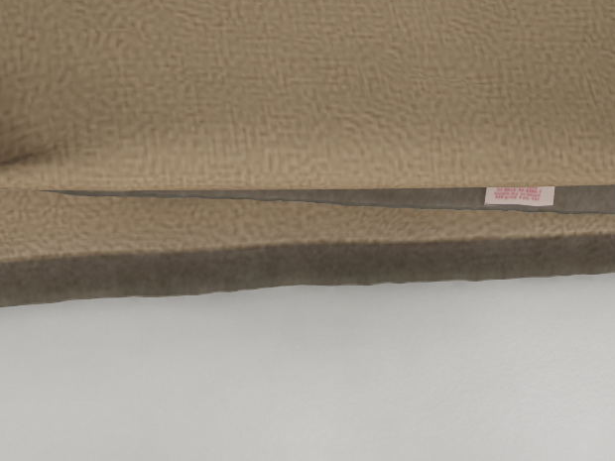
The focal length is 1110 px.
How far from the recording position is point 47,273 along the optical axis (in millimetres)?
371

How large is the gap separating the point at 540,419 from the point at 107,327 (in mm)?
182

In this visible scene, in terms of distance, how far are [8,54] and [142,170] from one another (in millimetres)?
36

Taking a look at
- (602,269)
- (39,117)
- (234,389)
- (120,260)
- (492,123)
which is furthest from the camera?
(602,269)

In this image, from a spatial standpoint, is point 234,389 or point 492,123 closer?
point 492,123

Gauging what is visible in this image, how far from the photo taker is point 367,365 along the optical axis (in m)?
0.422

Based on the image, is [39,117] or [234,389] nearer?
[39,117]

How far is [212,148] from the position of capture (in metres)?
0.217

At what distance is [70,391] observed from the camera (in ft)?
1.274

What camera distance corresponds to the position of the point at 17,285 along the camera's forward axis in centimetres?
36.9

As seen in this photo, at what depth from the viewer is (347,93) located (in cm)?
23.1

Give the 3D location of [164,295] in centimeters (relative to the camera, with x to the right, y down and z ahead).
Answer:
(-5.0, 2.3, 38.6)

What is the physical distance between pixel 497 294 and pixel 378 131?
0.708ft

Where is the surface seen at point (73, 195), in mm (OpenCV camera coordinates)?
(-78, -12, 367)

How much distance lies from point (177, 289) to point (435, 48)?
0.173 meters

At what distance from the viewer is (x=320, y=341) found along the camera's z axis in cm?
41.3

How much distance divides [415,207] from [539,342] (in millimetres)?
83

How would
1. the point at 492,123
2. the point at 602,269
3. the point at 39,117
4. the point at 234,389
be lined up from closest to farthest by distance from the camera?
the point at 39,117, the point at 492,123, the point at 234,389, the point at 602,269

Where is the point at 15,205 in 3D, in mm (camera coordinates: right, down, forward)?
(-97, -8, 362)

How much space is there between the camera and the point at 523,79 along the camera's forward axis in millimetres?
244

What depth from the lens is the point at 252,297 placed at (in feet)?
1.313

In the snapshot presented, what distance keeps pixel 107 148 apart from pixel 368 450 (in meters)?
0.250
